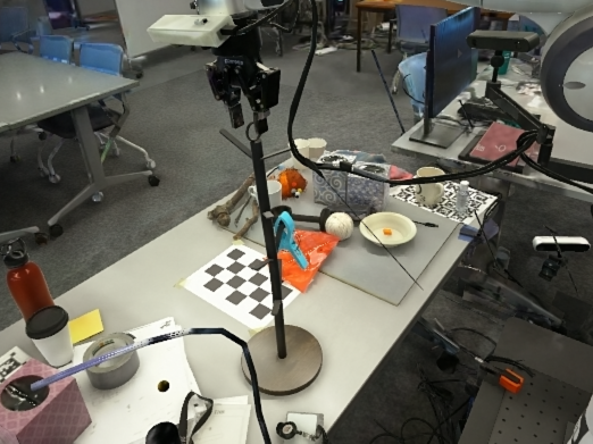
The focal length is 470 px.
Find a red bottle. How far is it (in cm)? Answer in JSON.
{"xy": [27, 292], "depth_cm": 97.9}
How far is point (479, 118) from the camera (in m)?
2.055
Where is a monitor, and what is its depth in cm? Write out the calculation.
Location: (443, 57)
Endpoints: (435, 147), (461, 10)
Span in the image = √((461 - 435)² + (147 - 10)²) = 139 px
Real span ≈ 51.9 cm
Distance = focal length · real span / span in the image = 470 · 51.9 / 139 = 175.5 cm
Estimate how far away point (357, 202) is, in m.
1.433
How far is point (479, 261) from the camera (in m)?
1.993
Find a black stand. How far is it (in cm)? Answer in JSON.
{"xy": [287, 351], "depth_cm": 98.8}
